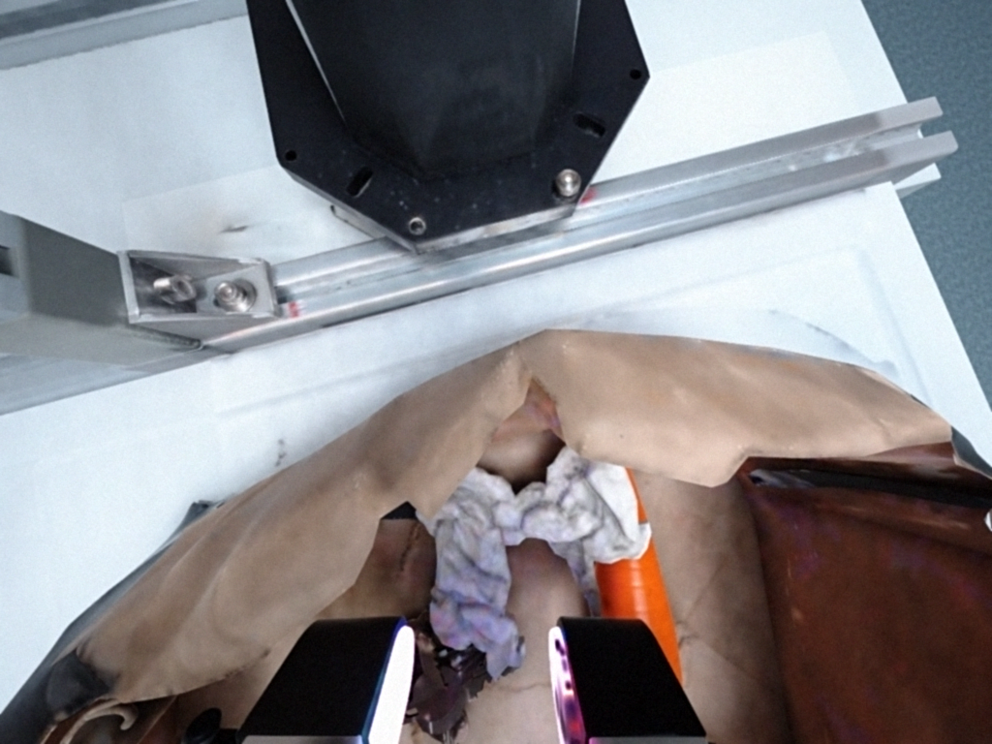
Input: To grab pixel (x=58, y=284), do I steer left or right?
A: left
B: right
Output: A
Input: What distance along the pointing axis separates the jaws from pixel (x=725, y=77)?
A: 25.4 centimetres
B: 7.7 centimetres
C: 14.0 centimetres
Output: C
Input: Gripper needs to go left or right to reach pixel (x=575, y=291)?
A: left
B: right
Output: B
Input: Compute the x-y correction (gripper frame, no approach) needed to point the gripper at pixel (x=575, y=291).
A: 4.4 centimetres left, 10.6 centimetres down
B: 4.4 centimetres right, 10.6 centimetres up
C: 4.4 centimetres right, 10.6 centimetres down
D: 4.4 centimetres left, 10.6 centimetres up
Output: B
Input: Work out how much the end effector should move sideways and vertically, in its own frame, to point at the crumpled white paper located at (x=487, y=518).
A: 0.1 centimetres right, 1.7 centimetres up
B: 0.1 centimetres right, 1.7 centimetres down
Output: A
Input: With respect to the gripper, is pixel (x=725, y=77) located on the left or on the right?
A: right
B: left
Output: A
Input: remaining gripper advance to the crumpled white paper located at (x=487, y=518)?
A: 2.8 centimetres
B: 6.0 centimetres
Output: A
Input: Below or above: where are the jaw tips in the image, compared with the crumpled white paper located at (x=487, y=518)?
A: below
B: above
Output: A
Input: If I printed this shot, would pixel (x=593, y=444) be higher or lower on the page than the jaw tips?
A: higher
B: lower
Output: A
